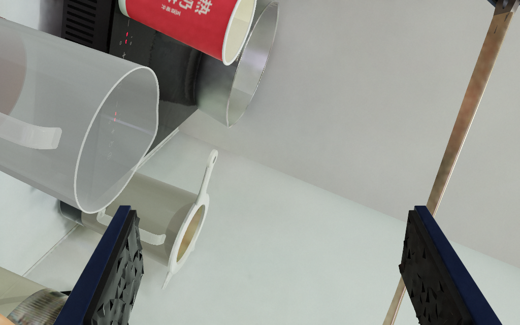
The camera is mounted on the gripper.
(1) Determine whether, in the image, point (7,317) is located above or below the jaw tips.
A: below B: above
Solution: A
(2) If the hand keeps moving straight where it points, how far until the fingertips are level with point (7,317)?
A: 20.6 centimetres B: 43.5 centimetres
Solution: A
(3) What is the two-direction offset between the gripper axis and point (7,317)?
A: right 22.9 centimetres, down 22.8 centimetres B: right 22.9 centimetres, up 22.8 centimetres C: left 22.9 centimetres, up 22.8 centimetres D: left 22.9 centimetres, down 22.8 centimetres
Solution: D
